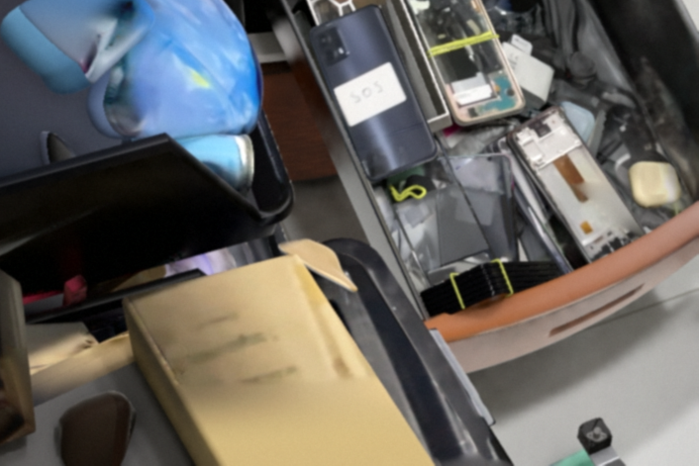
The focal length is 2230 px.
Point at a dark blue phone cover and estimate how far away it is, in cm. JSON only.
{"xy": [389, 103], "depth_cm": 220.3}
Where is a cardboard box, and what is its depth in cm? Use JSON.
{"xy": [301, 403], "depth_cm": 171.1}
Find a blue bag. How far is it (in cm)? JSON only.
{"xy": [201, 45], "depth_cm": 195.7}
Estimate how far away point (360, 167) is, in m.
2.121
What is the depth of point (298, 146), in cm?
249.0
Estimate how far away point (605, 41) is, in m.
2.367
